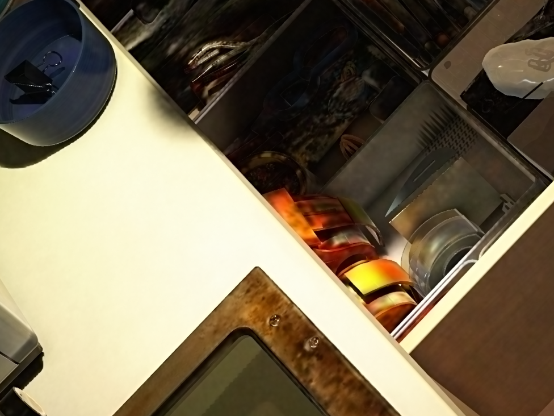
Question: Calculate the distance from the spot at pixel <218, 212> to the scissors at <273, 110>.
Options: 0.14 metres | 0.58 metres | 0.07 metres | 0.28 metres
Answer: 0.28 metres

Question: Out of the spot at pixel <304, 352> and the spot at pixel <401, 220>, which is closer in?
Options: the spot at pixel <304, 352> | the spot at pixel <401, 220>
Answer: the spot at pixel <304, 352>

Question: I'd like to know which is nearer the camera: the scissors at <273, 110> or the spot at pixel <218, 212>.
Options: the spot at pixel <218, 212> | the scissors at <273, 110>
Answer: the spot at pixel <218, 212>

Question: what depth is the spot at pixel <79, 46> at
Options: 2.98 metres | 1.05 metres | 5.04 metres | 1.77 metres
Answer: 1.77 metres

Question: In the actual world, the spot at pixel <304, 352> is how far from the spot at pixel <74, 358>?
Options: 0.25 metres | 0.52 metres
Answer: 0.25 metres

Question: Does the spot at pixel <39, 125> sit beyond the 0.68 metres mark from the camera?
Options: No | Yes
Answer: Yes

